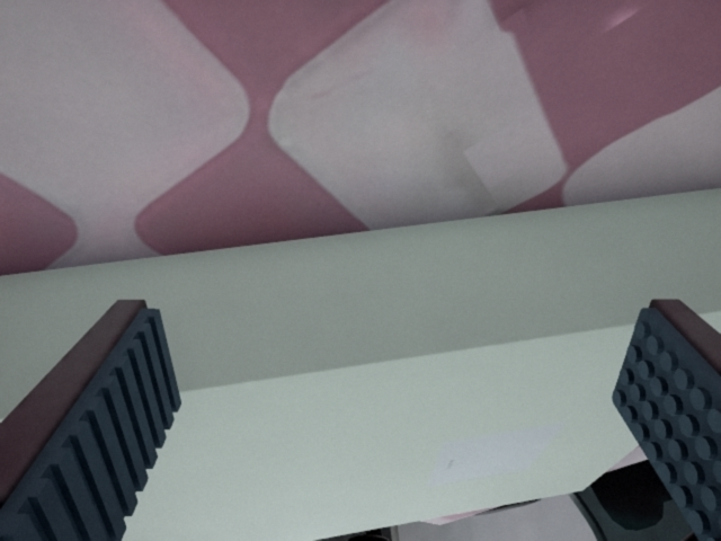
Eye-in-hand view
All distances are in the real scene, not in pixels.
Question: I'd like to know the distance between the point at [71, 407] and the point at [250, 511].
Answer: approximately 0.220 m

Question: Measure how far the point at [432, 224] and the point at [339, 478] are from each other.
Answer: approximately 0.133 m

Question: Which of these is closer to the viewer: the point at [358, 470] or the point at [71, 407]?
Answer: the point at [71, 407]

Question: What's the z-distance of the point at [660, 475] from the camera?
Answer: approximately 0.078 m

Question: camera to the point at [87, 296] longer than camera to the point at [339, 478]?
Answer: no

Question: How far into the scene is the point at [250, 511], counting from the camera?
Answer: approximately 0.256 m

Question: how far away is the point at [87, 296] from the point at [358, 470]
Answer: approximately 0.142 m

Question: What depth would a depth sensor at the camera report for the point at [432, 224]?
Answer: approximately 0.191 m

